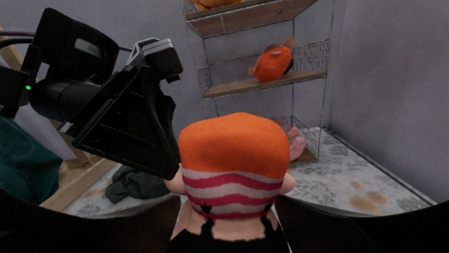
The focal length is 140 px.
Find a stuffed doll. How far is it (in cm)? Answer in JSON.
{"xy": [271, 57], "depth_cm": 32.9}
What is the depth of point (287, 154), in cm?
8.8
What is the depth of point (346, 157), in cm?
42.1
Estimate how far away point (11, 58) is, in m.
0.445
